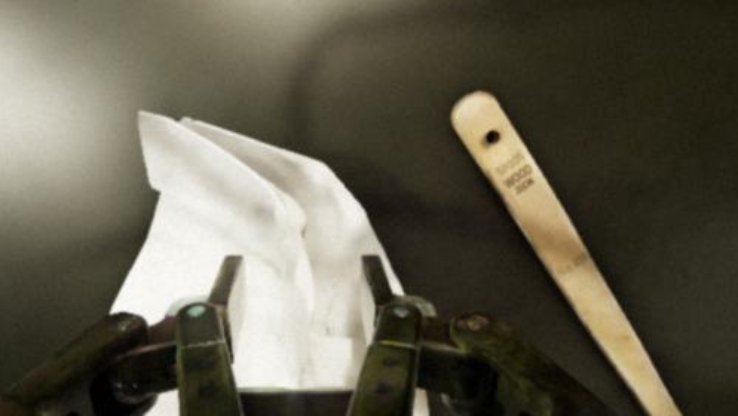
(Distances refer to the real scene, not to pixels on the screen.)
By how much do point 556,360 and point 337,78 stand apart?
171 millimetres

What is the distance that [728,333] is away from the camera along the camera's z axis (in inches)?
10.13

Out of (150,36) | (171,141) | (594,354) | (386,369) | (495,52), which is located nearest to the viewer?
(386,369)

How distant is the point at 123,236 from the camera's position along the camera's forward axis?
199mm

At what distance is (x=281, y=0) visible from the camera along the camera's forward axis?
20.1 centimetres

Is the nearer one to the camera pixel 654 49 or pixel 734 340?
pixel 654 49

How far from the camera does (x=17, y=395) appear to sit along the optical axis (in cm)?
9.0

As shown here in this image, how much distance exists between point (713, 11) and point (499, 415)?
0.209m

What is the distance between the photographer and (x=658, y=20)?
0.760 feet

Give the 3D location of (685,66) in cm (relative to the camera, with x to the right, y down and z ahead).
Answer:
(13.7, -6.2, 23.6)

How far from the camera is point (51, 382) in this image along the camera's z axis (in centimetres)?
9.5

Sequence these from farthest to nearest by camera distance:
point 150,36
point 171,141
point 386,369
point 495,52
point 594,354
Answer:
point 594,354
point 495,52
point 150,36
point 171,141
point 386,369

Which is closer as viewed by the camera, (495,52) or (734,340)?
(495,52)

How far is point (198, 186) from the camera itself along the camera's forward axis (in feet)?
0.544

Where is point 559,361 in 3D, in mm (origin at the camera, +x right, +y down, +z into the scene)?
(91, 76, 243)

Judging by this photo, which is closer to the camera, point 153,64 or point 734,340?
point 153,64

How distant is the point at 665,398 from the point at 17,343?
1.012 ft

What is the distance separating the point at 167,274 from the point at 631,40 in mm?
228

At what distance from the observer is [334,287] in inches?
8.36

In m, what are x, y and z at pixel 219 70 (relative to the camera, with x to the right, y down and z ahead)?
(-0.065, -0.058, 0.199)

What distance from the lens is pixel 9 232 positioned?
7.48 inches

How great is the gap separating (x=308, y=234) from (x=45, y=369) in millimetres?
106

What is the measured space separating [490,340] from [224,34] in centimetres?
15.9
